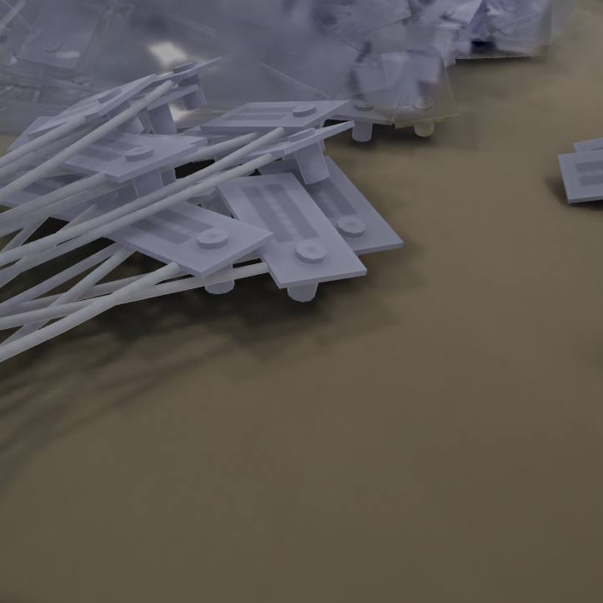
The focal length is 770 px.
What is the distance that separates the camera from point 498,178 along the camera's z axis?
230 mm

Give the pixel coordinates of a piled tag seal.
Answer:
(197, 241)

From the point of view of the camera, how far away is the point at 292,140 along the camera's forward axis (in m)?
0.182

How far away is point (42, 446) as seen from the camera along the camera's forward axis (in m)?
0.131

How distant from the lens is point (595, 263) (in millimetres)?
191

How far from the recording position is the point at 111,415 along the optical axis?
5.44 inches

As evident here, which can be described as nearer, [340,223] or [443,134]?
[340,223]

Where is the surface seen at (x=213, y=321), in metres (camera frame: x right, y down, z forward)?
(-0.019, 0.004, 0.164)

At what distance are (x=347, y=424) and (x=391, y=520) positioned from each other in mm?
22

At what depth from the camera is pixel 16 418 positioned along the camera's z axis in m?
0.137

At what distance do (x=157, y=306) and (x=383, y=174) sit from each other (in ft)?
0.301

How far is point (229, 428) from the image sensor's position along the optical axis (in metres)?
0.137

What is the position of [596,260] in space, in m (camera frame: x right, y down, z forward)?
(0.073, -0.010, 0.192)

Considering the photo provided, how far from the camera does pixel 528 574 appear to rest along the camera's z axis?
114 millimetres

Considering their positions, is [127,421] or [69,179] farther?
[69,179]

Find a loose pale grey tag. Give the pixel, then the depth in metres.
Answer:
[600,177], 0.219 metres

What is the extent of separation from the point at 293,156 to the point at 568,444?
0.370 feet

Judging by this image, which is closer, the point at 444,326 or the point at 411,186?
the point at 444,326

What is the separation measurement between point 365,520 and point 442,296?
0.069 metres
